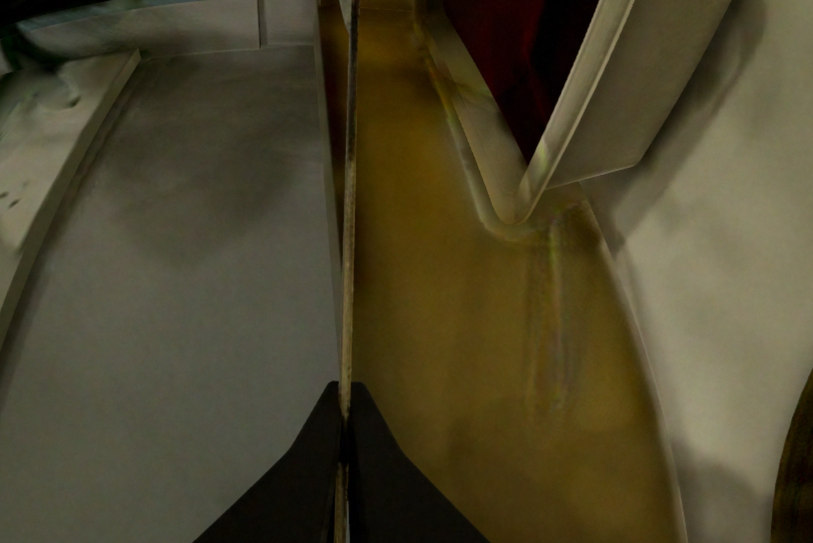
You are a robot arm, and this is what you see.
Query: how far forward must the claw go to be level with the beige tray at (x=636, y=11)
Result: The beige tray at (x=636, y=11) is 0.033 m ahead.
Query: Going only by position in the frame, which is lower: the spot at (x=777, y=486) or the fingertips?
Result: In the frame, the spot at (x=777, y=486) appears lower than the fingertips.
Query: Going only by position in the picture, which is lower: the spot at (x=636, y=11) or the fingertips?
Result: The fingertips are lower in the picture.
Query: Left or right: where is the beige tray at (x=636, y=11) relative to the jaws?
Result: Looks like right.
